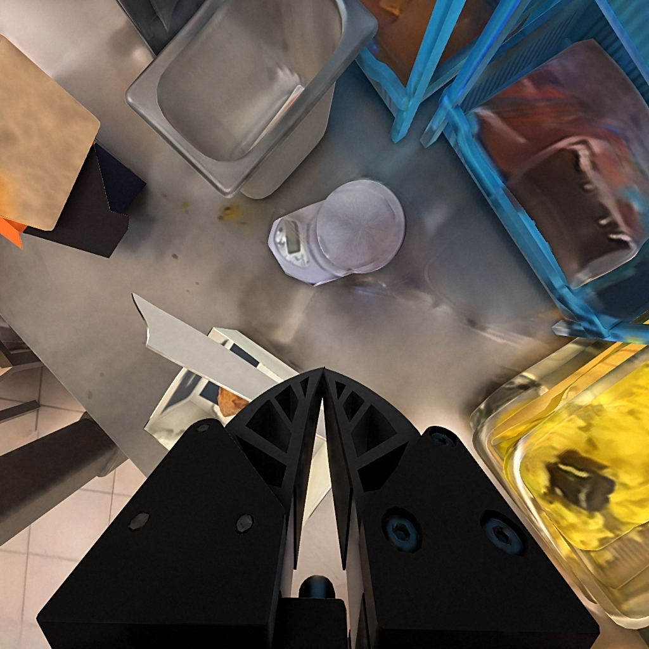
depth of the white round scale located at (340, 225)	244 mm
pixel (197, 153)/pixel (640, 522) farther from lens	Pixel (640, 522)
lens-to-rectangular tray located at (628, 598) distance	249 mm
spatial distance the white round scale located at (340, 225) to the small steel tub located at (280, 82)	169 mm
the small steel tub located at (280, 82) camera distance	246 mm
